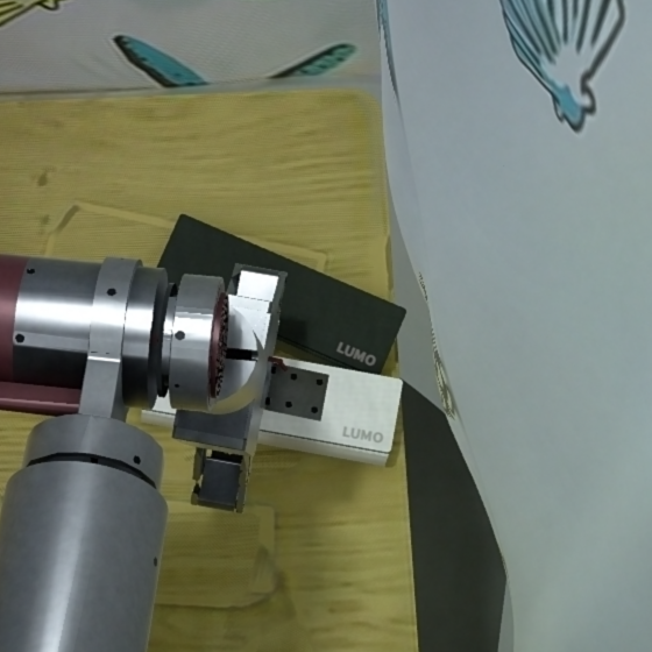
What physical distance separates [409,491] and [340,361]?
79.3 cm

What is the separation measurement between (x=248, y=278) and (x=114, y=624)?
0.416 m

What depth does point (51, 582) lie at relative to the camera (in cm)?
87.6

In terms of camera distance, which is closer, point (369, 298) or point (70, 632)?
point (70, 632)

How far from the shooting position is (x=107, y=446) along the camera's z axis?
919 mm

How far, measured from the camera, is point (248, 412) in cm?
112.7

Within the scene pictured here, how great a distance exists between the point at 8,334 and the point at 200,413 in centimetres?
19.5

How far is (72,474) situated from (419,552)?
1233 millimetres

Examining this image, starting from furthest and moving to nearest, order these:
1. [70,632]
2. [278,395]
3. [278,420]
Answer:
1. [278,420]
2. [278,395]
3. [70,632]

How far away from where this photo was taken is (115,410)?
94.7 cm

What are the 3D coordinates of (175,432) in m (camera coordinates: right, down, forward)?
(-0.080, 0.057, 1.127)

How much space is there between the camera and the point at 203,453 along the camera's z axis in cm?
123.3

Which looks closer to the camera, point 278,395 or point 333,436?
point 278,395

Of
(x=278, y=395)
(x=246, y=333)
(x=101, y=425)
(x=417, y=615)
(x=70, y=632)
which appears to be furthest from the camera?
(x=417, y=615)

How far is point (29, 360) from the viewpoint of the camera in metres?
0.956

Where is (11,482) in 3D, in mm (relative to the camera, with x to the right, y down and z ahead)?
(-137, 68, 921)

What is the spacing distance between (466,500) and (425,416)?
0.097 metres

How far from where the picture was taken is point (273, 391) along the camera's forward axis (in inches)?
47.08

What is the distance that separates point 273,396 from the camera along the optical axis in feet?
3.923

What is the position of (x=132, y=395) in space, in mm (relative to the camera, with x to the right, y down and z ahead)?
(-88, 31, 964)

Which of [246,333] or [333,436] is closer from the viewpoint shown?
[246,333]

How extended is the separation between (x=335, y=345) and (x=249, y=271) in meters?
0.117

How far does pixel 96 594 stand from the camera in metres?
0.877
